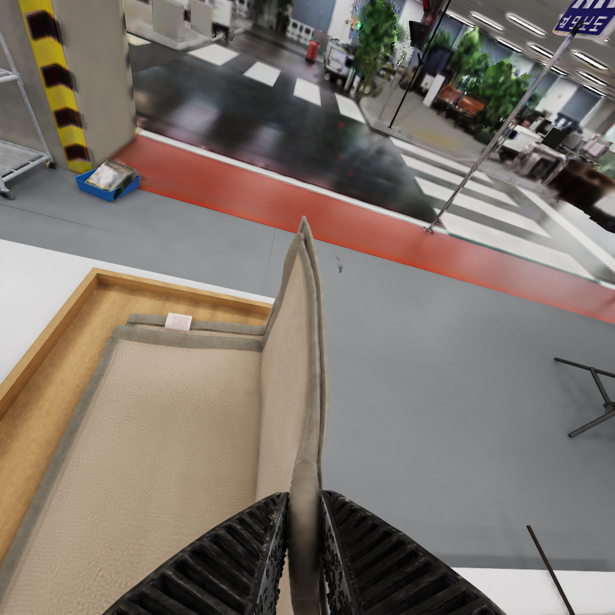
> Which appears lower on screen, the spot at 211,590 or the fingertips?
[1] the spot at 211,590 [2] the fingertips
[1]
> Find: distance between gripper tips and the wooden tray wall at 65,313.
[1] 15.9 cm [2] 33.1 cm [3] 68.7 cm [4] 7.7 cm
[2]
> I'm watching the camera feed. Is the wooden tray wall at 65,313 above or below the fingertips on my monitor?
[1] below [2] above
[2]
